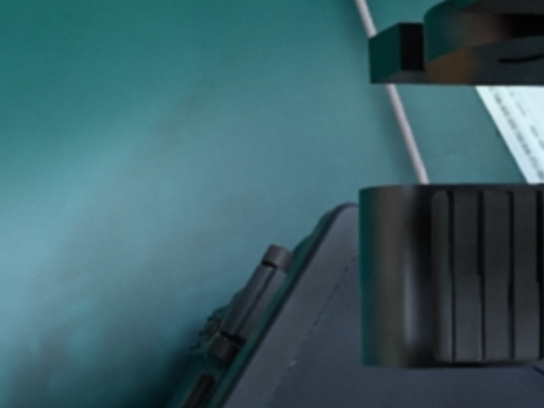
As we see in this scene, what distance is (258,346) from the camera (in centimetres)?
16.6

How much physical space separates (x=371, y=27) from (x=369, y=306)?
249 mm

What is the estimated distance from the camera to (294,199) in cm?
32.5

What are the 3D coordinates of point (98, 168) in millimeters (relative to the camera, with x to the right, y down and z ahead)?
(-63, -13, 302)

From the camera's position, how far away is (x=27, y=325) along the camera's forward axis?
28.1cm

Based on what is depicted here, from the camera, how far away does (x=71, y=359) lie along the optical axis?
0.283 metres

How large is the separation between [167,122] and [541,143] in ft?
0.516

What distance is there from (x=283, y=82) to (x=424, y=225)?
0.236 meters

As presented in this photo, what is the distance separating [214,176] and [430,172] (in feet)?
0.296

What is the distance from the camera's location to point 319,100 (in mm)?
338

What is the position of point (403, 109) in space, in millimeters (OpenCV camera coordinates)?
(52, -37, 350)

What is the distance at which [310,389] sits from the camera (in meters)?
0.169

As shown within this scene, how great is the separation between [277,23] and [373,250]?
24.5cm

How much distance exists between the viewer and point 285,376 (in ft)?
0.546

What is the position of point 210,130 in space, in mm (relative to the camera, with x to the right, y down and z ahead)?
(-23, -28, 320)

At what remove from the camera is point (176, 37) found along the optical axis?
32.4 centimetres

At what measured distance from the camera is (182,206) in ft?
1.014
